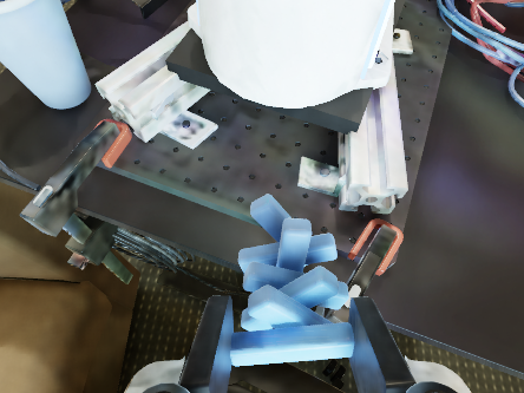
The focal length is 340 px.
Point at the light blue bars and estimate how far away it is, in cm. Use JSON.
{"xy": [289, 305], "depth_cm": 10.5}
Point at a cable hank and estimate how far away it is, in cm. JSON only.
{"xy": [509, 41], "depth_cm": 36.6}
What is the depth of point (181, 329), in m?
0.904
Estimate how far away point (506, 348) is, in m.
0.260
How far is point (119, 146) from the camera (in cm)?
30.0
